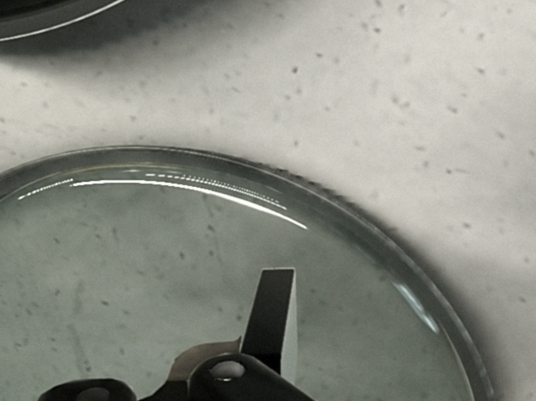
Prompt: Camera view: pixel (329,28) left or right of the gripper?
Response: left

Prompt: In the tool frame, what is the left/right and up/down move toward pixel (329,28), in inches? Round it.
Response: left 1, then up 2

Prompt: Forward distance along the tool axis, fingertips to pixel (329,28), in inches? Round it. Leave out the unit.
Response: 4

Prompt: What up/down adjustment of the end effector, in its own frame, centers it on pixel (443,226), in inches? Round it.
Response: down 1

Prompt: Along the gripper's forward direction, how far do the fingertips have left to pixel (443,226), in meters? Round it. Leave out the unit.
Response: 0.11

